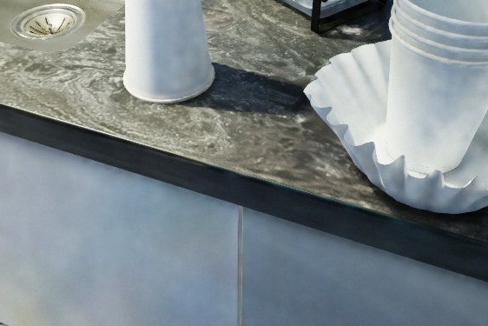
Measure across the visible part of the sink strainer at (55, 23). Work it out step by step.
Physical span ≈ 8.4 cm
Endpoints: (24, 23), (73, 23)
Apparent span = 73 - 24 = 49 px
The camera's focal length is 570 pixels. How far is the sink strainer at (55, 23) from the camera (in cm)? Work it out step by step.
Depth = focal length × physical span / apparent span = 570 × 8.4 / 49 = 97.7 cm
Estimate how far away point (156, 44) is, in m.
0.488
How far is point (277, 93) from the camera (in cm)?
52.6
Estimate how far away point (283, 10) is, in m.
0.651
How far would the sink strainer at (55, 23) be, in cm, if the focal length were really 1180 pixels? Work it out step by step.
Depth = focal length × physical span / apparent span = 1180 × 8.4 / 49 = 202.3 cm
